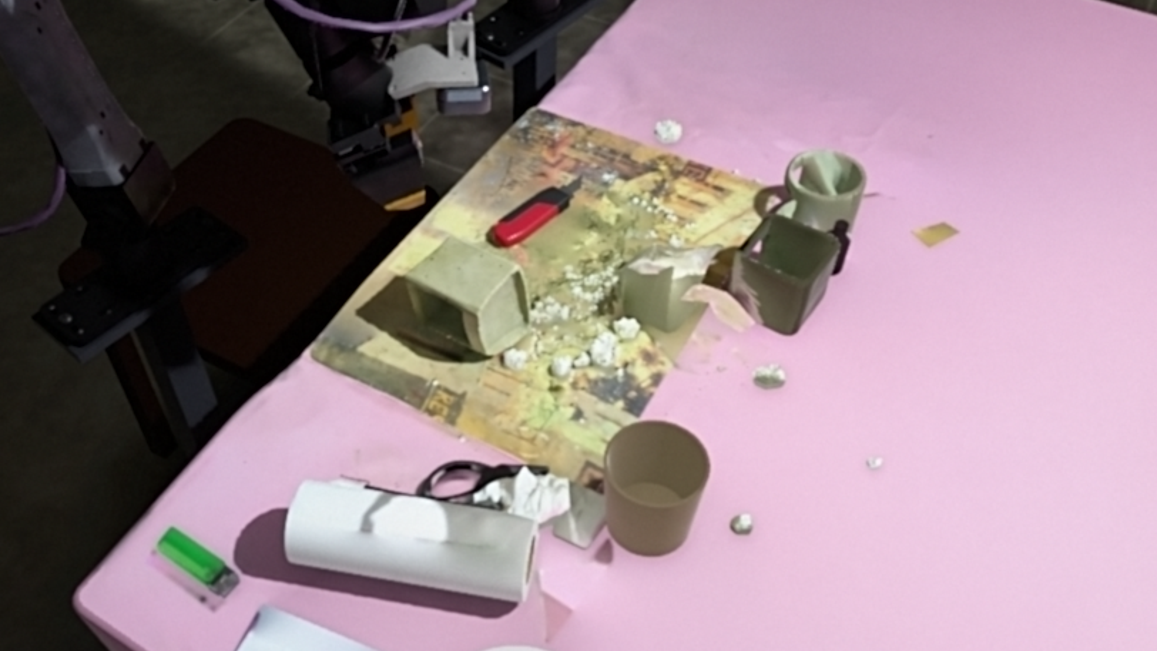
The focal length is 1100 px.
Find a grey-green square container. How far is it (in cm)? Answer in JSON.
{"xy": [478, 314], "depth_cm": 97.5}
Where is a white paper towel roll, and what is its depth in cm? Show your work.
Pixel: (399, 544)
Edges: (287, 518), (534, 560)
Size in pixels = sqrt((534 - 287)^2 + (560 - 518)^2) = 251 px
Actual size: about 19.6 cm
Distance = focal length * actual size / size in pixels = 1100 * 19.6 / 251 = 85.9 cm
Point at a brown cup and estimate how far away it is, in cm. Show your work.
Pixel: (640, 486)
Edges: (656, 420), (656, 556)
Size in pixels = 556 - 420 = 136 px
Actual size: about 11.2 cm
Distance = focal length * actual size / size in pixels = 1100 * 11.2 / 136 = 90.6 cm
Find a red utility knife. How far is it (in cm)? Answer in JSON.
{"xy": [546, 204], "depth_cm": 115.8}
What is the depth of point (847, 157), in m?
1.12
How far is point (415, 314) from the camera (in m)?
1.08
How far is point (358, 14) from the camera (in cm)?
77.5
